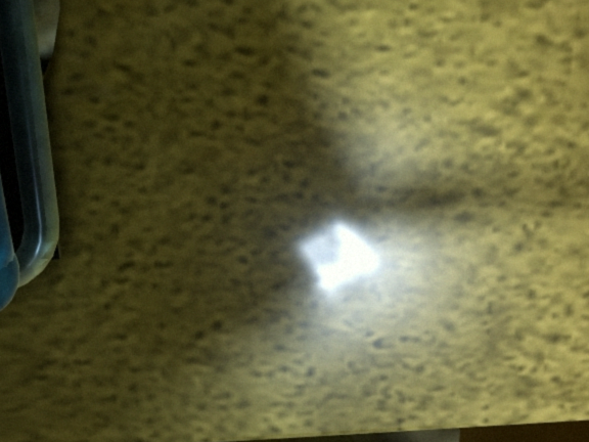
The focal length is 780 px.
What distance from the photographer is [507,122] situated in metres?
0.21

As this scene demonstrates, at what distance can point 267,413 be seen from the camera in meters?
0.23

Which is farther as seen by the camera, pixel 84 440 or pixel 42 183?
pixel 84 440

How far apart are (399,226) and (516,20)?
6.1 centimetres

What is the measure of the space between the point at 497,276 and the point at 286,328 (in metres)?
0.06

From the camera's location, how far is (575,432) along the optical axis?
2.299 ft

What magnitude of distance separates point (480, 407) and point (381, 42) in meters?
0.12

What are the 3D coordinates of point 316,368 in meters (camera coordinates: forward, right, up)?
(0.228, 0.006, -0.043)

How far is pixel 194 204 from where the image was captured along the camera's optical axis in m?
0.21

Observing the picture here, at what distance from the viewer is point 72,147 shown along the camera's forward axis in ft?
0.66

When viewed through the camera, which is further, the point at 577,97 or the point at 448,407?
the point at 448,407

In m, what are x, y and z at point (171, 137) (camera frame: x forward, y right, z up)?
(0.202, -0.032, 0.022)

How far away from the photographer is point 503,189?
0.21 m

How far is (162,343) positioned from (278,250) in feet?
0.14

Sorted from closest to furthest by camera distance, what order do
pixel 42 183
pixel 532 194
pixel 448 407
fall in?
1. pixel 42 183
2. pixel 532 194
3. pixel 448 407

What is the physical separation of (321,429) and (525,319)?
0.07 meters

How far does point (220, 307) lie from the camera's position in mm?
220

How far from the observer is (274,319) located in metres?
0.22

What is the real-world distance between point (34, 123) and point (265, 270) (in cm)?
7.2

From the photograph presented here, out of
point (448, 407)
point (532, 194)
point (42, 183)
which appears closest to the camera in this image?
point (42, 183)

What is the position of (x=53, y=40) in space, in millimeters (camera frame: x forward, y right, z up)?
(335, -104, 78)

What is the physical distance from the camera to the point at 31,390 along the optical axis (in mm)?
224

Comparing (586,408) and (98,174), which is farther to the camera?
(586,408)
